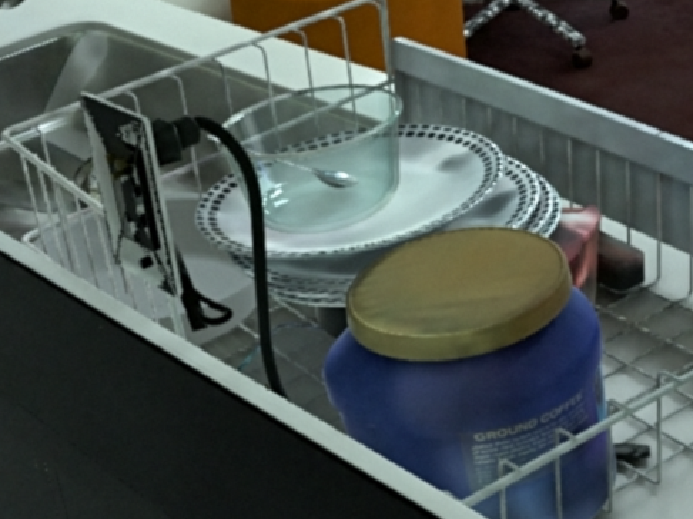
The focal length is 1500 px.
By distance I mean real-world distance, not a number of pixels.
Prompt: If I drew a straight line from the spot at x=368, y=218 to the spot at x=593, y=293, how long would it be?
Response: About 0.19m

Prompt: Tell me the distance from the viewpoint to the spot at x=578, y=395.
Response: About 0.95m

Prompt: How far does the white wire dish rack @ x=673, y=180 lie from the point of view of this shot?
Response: About 1.22m

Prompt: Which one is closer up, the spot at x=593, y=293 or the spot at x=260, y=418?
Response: The spot at x=260, y=418

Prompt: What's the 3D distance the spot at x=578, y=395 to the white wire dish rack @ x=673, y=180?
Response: About 0.33m

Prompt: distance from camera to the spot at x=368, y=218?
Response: About 1.23m

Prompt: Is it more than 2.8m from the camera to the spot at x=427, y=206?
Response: Nope

